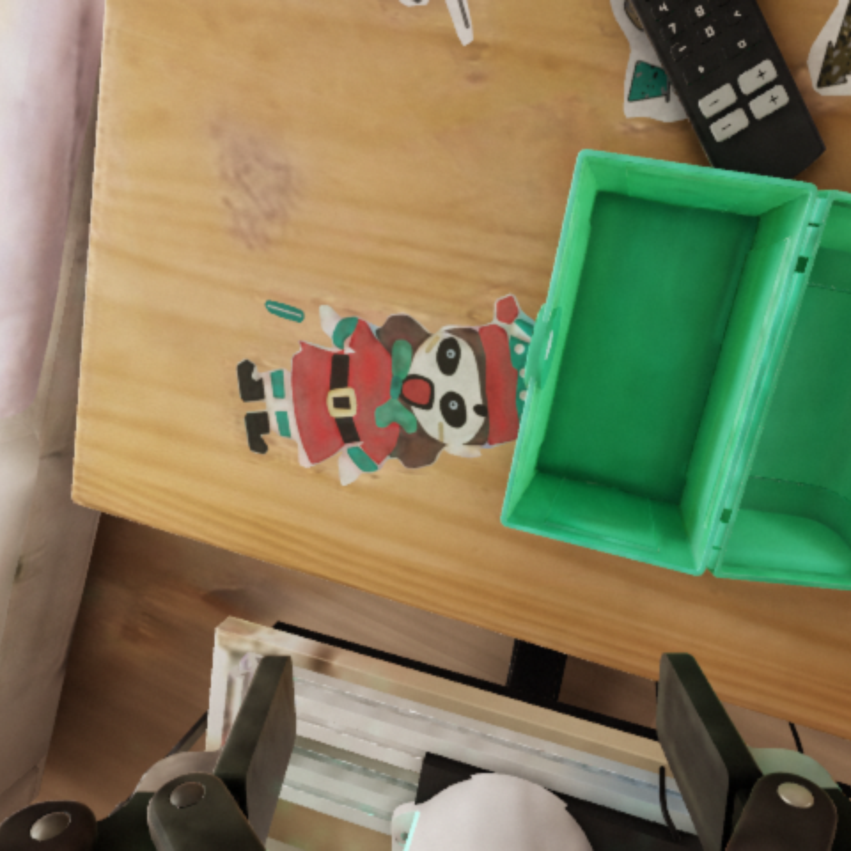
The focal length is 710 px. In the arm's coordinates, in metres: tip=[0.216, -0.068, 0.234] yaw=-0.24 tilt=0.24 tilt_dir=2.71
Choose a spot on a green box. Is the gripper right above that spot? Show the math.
Green box: at (765, 311)
Spot straight below the gripper: (543, 470)
Offset right in the image ≈ 0.078 m
Offset up in the image ≈ 0.076 m
Image right, in the arm's axes = (cos(yaw), sin(yaw)) = (cos(-0.24), sin(-0.24)) = (0.971, -0.238)
Image up, in the arm's axes = (-sin(yaw), cos(yaw)) = (0.238, 0.971)
Move = offset right · image right + offset up · image up = 0.078 · (0.971, -0.238) + 0.076 · (0.238, 0.971) = (0.094, 0.055) m
Target = tip + move = (0.216, -0.068) + (0.094, 0.055) = (0.310, -0.013) m
Distance to move = √(0.094² + 0.055²) = 0.109 m
Lined up (within 0.02 m)? 0.109 ≥ 0.02, so no
